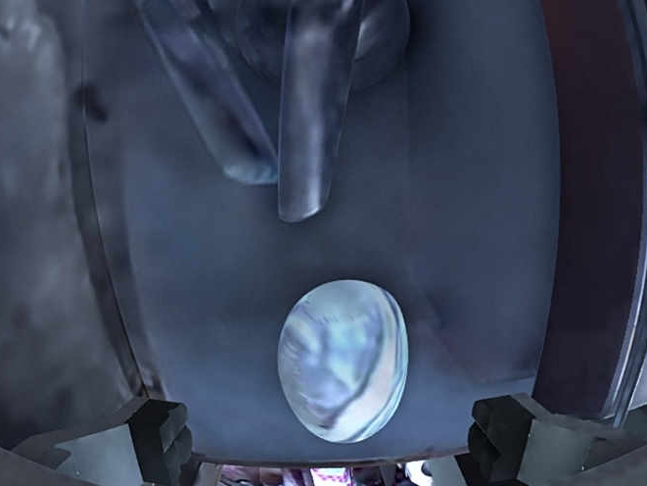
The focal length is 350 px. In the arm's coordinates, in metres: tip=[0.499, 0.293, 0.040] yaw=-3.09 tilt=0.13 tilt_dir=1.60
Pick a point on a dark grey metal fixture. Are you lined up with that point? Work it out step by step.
Dark grey metal fixture: at (350, 33)
Going straight down, the gripper lands at: (327, 308)
Gap right in the image ≈ 0.009 m
Gap up in the image ≈ 0.117 m
Image right, in the arm's axes = (cos(yaw), sin(yaw)) = (cos(-3.09), sin(-3.09)) = (-0.999, -0.052)
Image up, in the arm's axes = (-sin(yaw), cos(yaw)) = (0.052, -0.999)
Move = gap right × image right + gap up × image up = 0.009 × (-0.999, -0.052) + 0.117 × (0.052, -0.999) = (-0.003, -0.117) m
Target = tip + move = (0.499, 0.293) + (-0.003, -0.117) = (0.496, 0.176) m
Length of the move = √((-0.003)² + (-0.117)²) = 0.117 m
Lined up (within 0.02 m)? 0.117 ≥ 0.02, so no
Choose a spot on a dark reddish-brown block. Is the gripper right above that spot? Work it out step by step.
Dark reddish-brown block: at (629, 201)
Going straight down, the gripper lands at: (327, 308)
Gap right in the image ≈ 0.145 m
Gap up in the image ≈ 0.063 m
Image right, in the arm's axes = (cos(yaw), sin(yaw)) = (cos(-3.09), sin(-3.09)) = (-0.999, -0.052)
Image up, in the arm's axes = (-sin(yaw), cos(yaw)) = (0.052, -0.999)
Move = gap right × image right + gap up × image up = 0.145 × (-0.999, -0.052) + 0.063 × (0.052, -0.999) = (-0.142, -0.070) m
Target = tip + move = (0.499, 0.293) + (-0.142, -0.070) = (0.357, 0.223) m
Length of the move = √((-0.142)² + (-0.070)²) = 0.158 m
Lined up (within 0.02 m)? 0.158 ≥ 0.02, so no
